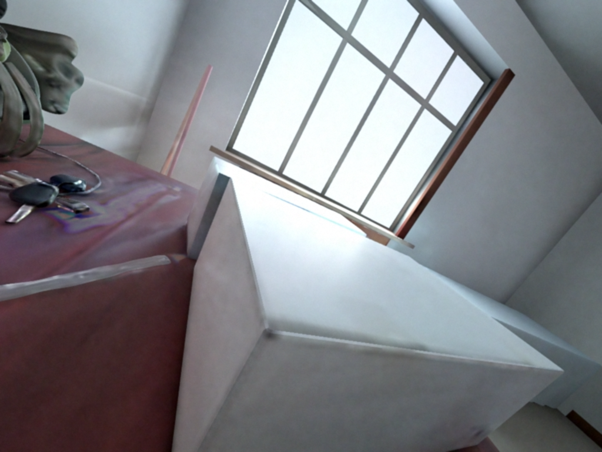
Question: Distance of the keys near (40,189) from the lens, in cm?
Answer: 27.8 cm or so.

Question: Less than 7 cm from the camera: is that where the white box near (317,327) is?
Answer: No.

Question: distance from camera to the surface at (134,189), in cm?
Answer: Approximately 43.6 cm.

